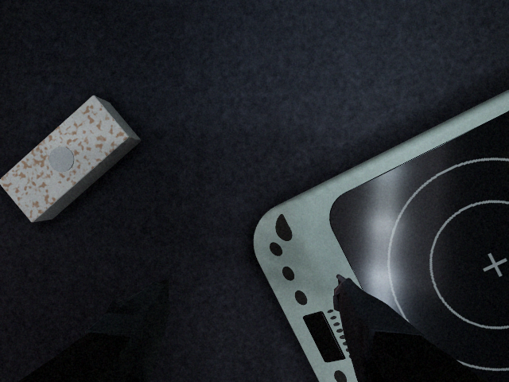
the white block near <88, 133> depth - 8.3 inches
gripper lateral delta to the white block near <88, 133> - left by 3.5 inches
lateral correction for the point at <342, 38> - right
the point at <149, 164> left or right of hand - left
forward gap from the gripper tips along the gripper's pointing direction to the point at <149, 164> - 4.3 inches
gripper lateral delta to the point at <144, 188> - left by 2.5 inches
